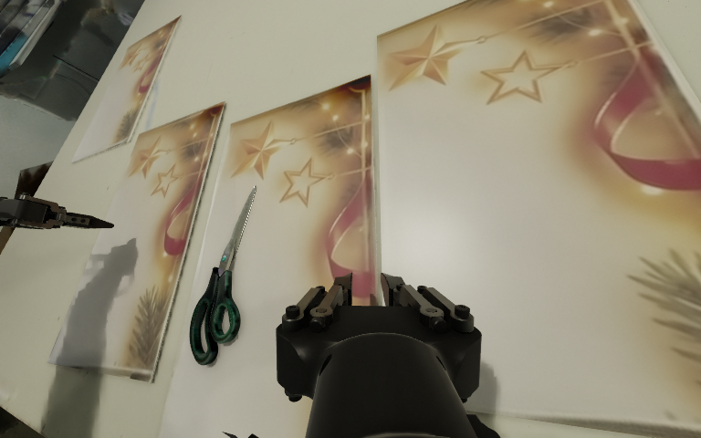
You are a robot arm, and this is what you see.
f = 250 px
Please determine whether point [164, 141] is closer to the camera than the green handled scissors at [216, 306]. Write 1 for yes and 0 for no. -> 0
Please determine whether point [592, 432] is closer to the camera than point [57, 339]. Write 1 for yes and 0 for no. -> 1
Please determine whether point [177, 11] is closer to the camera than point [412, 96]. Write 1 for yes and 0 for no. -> 0
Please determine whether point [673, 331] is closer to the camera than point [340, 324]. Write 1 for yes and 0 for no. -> 0
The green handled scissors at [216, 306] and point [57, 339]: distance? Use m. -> roughly 0.386 meters
